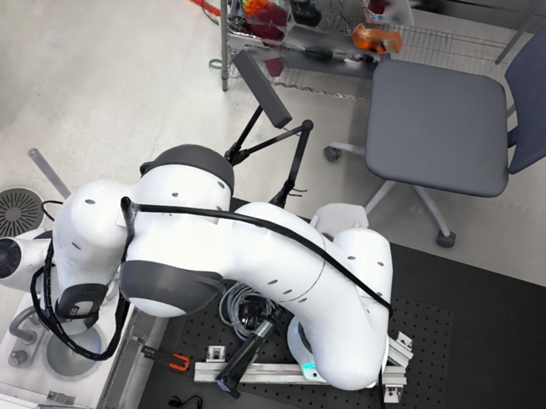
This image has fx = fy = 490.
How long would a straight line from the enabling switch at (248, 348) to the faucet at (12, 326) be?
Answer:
0.600 m
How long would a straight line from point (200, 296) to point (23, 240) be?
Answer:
0.450 m
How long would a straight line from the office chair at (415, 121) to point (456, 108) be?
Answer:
0.162 m
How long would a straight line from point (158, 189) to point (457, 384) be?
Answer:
0.896 m
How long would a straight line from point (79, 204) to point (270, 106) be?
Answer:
0.444 m
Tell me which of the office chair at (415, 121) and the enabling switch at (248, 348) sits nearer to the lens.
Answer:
the enabling switch
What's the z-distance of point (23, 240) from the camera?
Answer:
0.839 m
